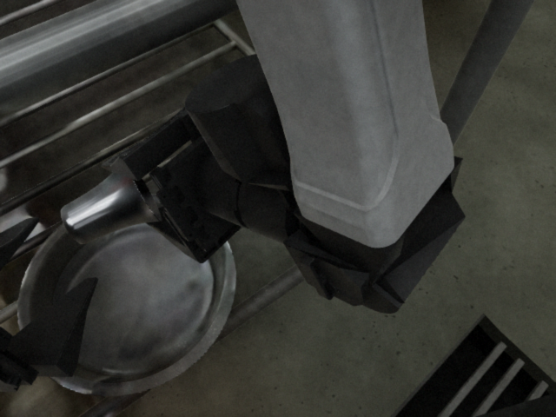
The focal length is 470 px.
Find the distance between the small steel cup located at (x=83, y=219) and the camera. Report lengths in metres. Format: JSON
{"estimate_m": 0.390}
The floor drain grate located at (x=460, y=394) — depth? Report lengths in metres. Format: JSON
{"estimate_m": 0.689}
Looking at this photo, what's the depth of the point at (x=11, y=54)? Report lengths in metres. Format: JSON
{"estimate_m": 0.181}
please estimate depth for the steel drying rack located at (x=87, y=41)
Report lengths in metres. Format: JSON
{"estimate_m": 0.191}
